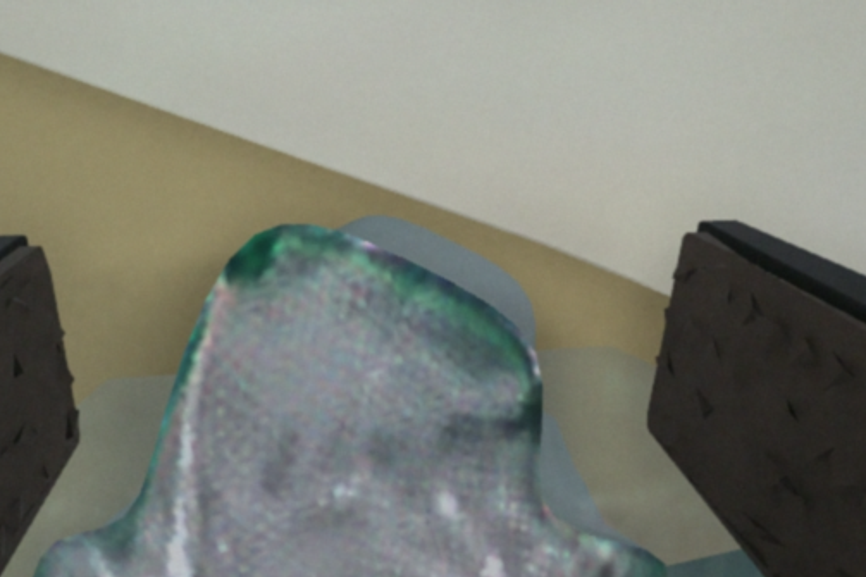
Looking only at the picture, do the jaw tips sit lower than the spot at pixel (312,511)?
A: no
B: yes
A: no
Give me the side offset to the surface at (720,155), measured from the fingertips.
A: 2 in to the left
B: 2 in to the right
B: 2 in to the right
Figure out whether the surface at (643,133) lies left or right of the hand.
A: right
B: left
A: right
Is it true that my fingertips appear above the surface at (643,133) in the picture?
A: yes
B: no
B: no
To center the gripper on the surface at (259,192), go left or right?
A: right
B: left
B: left
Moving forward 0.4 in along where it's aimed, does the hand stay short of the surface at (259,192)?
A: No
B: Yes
B: Yes
